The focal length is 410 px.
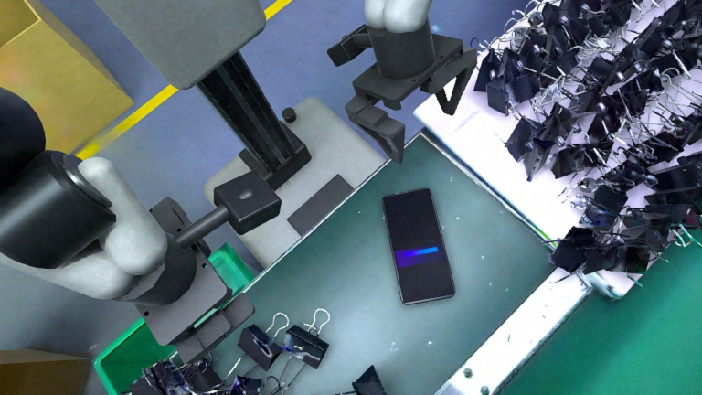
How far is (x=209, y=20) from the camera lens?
51.9 centimetres

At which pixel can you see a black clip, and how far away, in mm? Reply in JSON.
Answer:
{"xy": [260, 342], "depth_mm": 500}

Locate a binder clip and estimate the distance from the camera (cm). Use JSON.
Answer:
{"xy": [582, 102], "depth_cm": 51.5}

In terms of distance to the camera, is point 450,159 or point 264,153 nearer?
point 450,159

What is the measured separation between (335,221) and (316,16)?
1330 mm

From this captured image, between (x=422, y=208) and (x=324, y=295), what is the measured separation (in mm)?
174

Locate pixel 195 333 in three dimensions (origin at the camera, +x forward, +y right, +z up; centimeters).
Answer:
(33.5, -12.8, -11.1)

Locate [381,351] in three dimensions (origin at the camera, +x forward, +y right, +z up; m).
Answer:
(0.499, 0.037, -0.188)

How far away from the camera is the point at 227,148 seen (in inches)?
58.61

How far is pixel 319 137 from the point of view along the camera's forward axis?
4.065 feet

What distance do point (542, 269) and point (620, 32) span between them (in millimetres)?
364

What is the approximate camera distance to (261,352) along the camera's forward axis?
1.632ft

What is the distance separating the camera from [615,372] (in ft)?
1.521

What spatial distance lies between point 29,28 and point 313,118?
33.91 inches

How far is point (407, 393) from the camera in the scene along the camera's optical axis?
1.573 feet

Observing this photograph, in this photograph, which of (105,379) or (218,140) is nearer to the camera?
(105,379)

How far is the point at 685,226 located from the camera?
457 millimetres

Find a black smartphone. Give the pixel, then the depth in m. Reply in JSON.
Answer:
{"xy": [420, 214], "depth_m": 0.542}

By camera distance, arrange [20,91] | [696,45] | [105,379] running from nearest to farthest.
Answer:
[696,45], [105,379], [20,91]

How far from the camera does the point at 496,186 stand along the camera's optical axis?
53.1 cm
